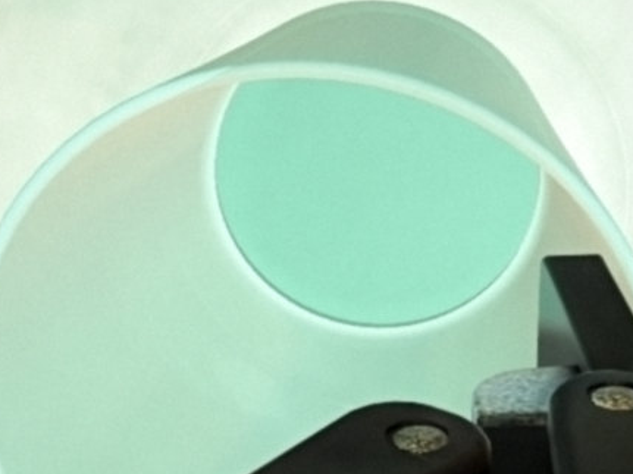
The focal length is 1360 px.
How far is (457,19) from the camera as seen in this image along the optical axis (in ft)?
0.717

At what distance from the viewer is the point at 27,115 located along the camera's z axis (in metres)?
0.210

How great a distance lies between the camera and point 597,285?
5.98 inches

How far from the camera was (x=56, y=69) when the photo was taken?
0.689ft

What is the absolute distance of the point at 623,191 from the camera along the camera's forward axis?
22.5 centimetres

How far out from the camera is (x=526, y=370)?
5.43 inches

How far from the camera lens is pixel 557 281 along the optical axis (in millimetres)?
154

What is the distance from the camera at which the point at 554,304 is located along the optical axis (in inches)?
6.02
